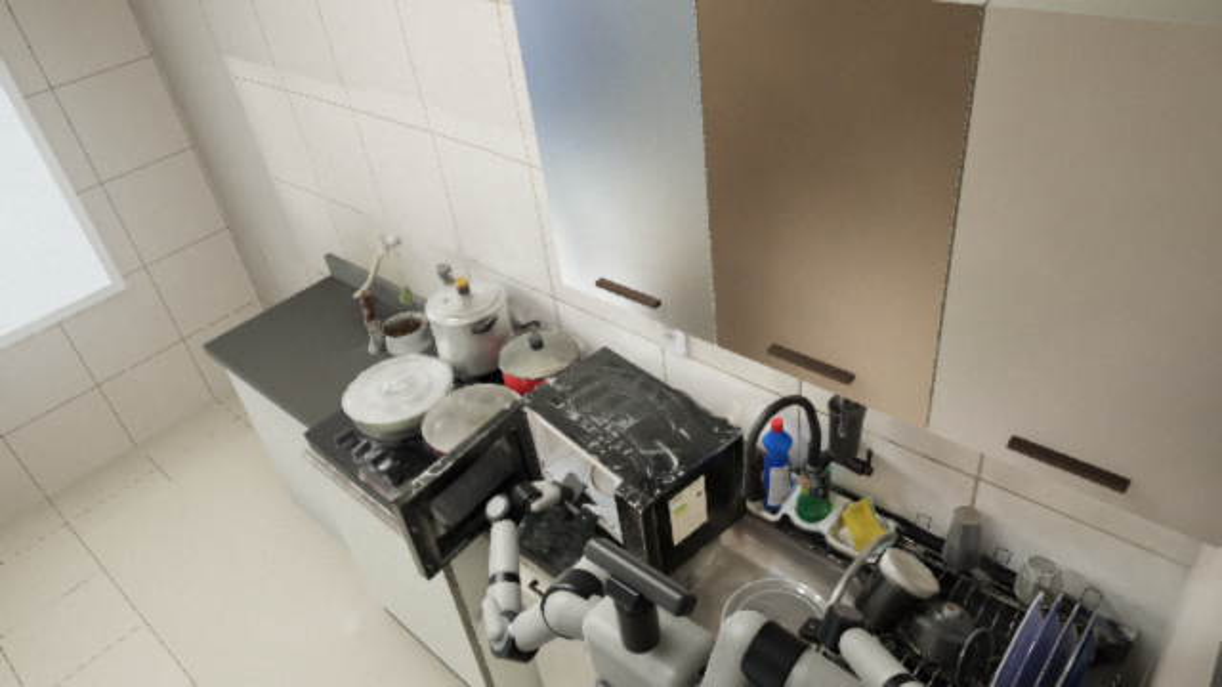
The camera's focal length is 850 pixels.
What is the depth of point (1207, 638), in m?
0.87
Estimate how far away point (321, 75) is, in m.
2.59
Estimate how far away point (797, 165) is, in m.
1.19
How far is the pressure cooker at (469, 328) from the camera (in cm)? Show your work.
Physical size ~ 28.0 cm
Opposite edges: (460, 278), (479, 375)
Size in pixels = sqrt((479 - 460)**2 + (375 - 278)**2) = 99 px
Depth = focal length * physical size / size in pixels = 850 * 28.0 / 99 = 240.4 cm
